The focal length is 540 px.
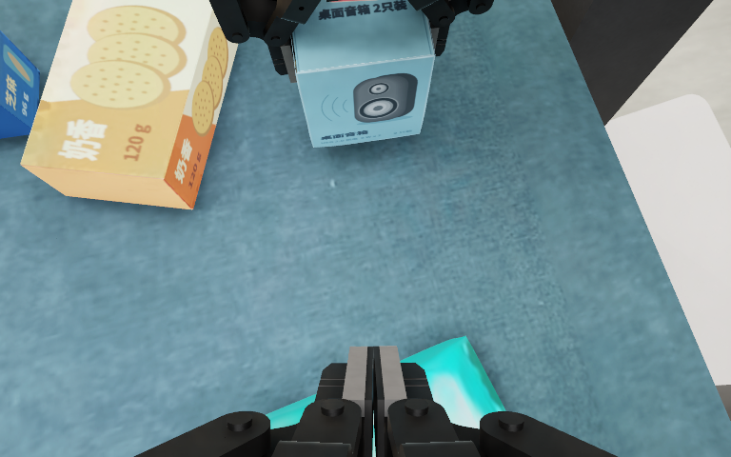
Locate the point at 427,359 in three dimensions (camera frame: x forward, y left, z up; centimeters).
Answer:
(30.5, -3.5, -7.4)

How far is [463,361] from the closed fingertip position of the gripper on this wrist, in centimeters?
16.8

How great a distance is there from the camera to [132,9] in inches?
13.27

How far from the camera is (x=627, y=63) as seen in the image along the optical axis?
1.970 feet

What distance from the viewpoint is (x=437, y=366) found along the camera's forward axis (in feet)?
0.982

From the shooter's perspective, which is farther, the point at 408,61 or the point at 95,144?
the point at 95,144

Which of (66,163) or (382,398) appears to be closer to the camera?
(382,398)

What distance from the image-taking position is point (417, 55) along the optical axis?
26.9 centimetres

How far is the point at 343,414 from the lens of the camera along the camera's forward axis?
0.111 m

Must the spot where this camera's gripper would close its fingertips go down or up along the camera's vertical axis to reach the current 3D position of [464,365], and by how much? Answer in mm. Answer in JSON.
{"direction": "down", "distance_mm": 32}

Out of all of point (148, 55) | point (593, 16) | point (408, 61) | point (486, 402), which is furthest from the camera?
point (593, 16)

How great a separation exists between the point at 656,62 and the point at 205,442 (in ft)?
2.192

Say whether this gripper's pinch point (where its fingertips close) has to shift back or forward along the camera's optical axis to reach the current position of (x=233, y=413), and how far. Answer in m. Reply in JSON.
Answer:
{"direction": "back", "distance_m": 0.039}

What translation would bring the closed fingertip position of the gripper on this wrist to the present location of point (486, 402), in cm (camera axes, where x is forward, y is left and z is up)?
(15.0, -6.5, -5.2)

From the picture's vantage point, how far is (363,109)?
1.011 feet

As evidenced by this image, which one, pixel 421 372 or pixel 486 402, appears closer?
pixel 421 372

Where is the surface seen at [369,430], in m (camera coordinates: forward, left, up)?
(0.121, -0.001, -0.045)

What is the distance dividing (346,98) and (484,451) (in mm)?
224

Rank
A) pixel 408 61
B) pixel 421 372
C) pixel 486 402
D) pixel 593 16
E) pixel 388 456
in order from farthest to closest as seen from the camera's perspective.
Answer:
pixel 593 16 > pixel 486 402 > pixel 408 61 > pixel 421 372 > pixel 388 456

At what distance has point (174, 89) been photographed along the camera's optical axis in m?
0.320

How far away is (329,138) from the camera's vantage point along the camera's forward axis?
13.24 inches

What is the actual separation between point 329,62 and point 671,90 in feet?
3.963

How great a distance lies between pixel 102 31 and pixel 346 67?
0.170 m

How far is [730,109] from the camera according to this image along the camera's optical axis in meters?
1.206

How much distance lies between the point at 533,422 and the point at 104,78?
313mm

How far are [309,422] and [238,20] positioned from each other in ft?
0.684

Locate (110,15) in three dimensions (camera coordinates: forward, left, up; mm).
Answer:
(336, 158, 132)
